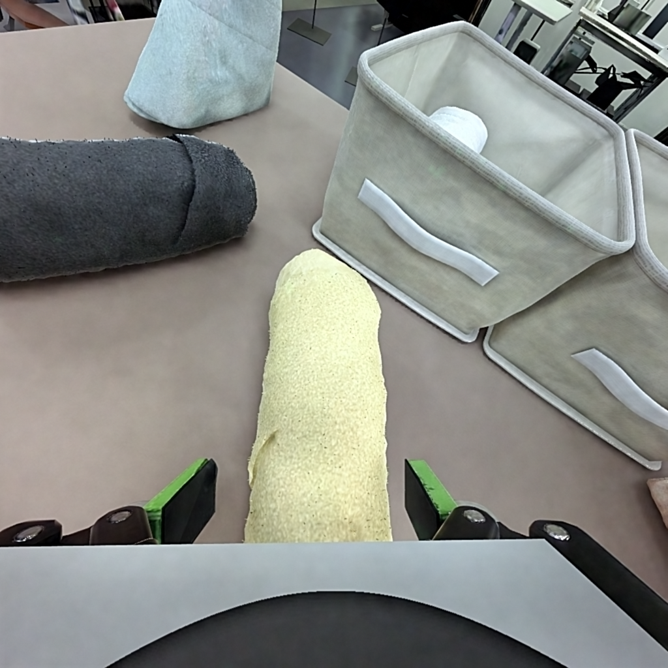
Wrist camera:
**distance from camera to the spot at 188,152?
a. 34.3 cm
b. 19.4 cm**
b

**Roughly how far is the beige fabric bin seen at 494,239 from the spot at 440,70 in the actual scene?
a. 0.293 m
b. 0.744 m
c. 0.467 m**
a

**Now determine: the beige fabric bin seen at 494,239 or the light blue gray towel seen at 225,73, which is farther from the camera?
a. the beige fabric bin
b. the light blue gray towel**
b

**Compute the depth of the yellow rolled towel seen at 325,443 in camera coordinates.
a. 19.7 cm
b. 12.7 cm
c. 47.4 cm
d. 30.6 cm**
b

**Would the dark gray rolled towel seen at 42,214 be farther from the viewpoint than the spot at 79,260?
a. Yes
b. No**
b

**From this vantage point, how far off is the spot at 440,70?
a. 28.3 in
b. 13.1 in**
b

